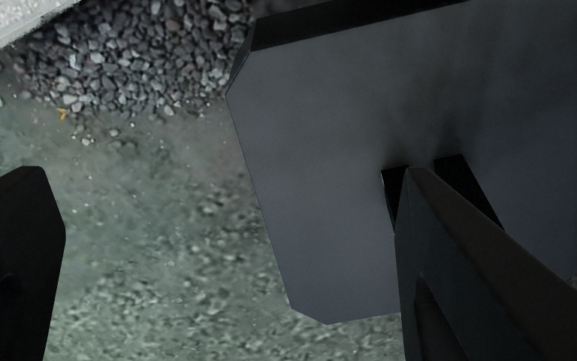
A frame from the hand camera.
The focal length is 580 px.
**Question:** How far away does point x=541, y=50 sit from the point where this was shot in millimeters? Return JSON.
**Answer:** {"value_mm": 920}

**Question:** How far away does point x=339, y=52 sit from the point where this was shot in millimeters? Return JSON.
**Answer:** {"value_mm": 923}

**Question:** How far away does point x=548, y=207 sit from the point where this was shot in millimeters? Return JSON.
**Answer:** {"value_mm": 1066}

